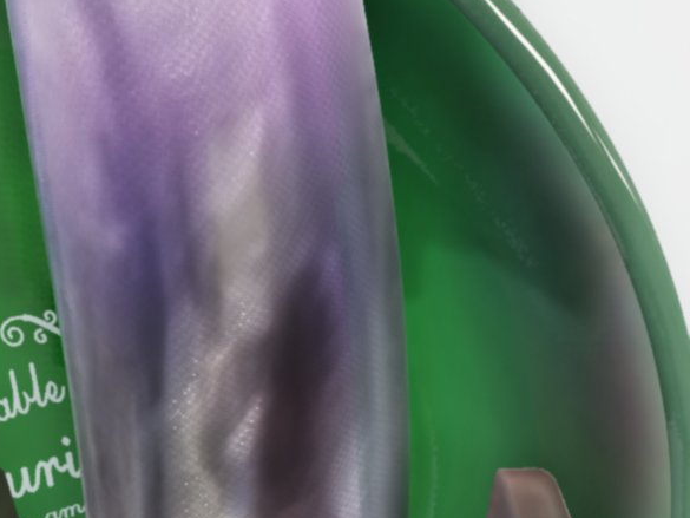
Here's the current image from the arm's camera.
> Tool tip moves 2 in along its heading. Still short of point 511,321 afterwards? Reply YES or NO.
NO
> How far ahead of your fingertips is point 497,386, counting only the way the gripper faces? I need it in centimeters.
around 3 cm
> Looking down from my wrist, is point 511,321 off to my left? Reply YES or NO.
NO
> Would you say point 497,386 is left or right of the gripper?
right
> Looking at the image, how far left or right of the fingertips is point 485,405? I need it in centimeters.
4 cm right
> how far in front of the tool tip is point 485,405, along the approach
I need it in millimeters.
around 28 mm
